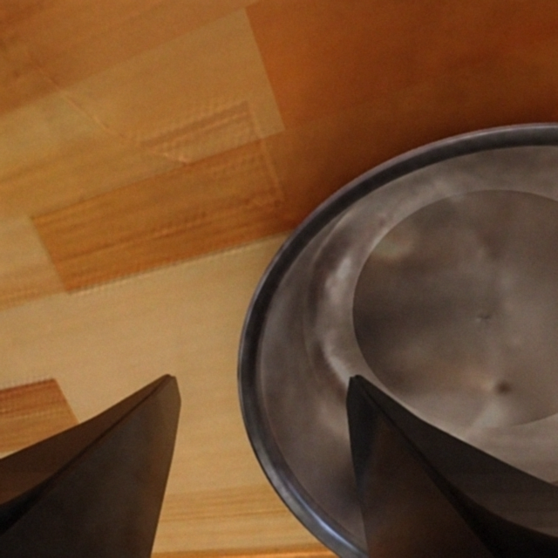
the point at (x=328, y=530) camera depth (cm): 13.3
the point at (x=449, y=486) distance from lens (cm): 6.2
the point at (x=545, y=446) distance from the point at (x=449, y=486) (cm): 11.4
the point at (x=498, y=384) distance to camera (cm): 15.5
the point at (x=554, y=231) camera distance (cm): 13.5
